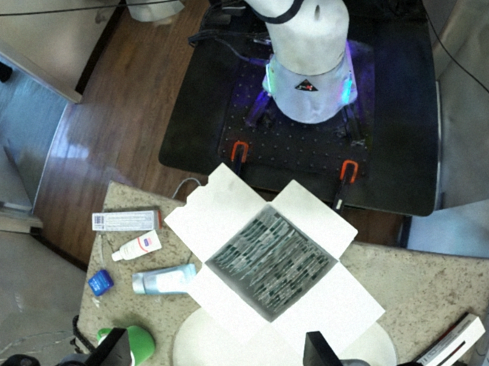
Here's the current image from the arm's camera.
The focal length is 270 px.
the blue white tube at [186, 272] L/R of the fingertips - Left.
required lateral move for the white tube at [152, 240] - Left.
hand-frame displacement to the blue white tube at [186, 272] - Left 6.3 cm / down 7.1 cm / forward 33.2 cm.
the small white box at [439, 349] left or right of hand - Right.
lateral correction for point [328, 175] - Right.
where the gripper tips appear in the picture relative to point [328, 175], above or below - Below.
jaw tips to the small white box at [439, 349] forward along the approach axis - 17.3 cm.
